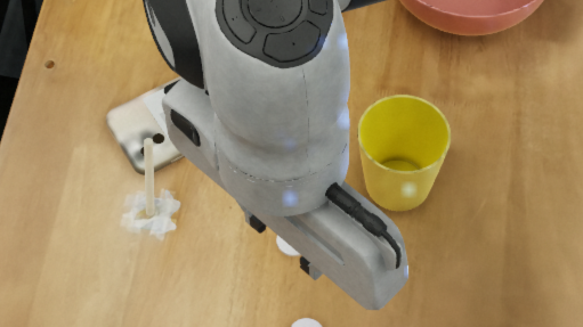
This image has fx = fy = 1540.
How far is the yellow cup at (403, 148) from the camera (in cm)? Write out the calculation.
Actual span ≈ 10.1 cm
Endpoints: (403, 94), (403, 210)
Span in pixels = 210 - 94 = 116 px
Distance = focal length * actual span / span in pixels = 1540 * 10.1 / 116 = 134.1 cm
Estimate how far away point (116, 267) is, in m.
1.293
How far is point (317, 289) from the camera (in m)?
1.281
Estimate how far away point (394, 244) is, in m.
0.983
